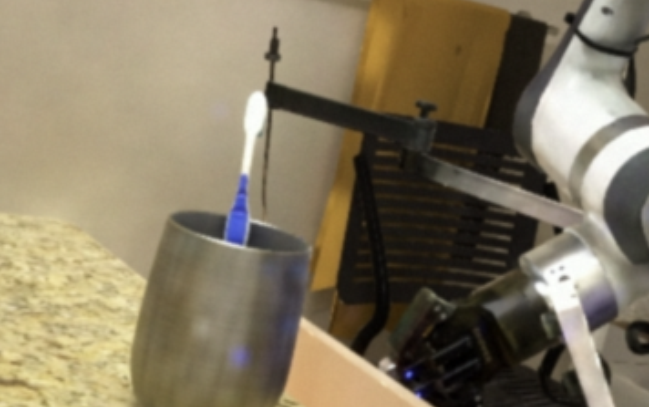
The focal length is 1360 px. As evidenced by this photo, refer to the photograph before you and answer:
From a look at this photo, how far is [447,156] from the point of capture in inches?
99.15

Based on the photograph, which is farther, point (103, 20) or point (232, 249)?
point (103, 20)

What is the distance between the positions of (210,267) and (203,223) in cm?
7.2

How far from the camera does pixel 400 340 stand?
1.141 m

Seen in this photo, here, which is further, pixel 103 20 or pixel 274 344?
pixel 103 20

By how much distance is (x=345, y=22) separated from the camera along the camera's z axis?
2.551 m

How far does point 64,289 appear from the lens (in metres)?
0.949

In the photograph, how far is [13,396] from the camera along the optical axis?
717mm

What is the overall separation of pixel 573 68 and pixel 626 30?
53 millimetres

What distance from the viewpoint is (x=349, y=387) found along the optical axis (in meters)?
1.106

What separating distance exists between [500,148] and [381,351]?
0.506 m

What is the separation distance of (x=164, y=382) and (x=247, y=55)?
1.801 meters

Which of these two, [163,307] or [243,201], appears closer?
[163,307]

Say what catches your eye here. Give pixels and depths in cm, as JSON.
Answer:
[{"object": "silver metal cup", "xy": [219, 382], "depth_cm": 69.9}]

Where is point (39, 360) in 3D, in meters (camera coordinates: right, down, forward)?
(-0.165, 0.091, 0.786)

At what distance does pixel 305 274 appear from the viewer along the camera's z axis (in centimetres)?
72.2

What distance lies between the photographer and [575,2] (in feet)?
9.206

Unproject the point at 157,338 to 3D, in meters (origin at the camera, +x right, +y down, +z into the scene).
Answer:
(-0.087, 0.070, 0.706)
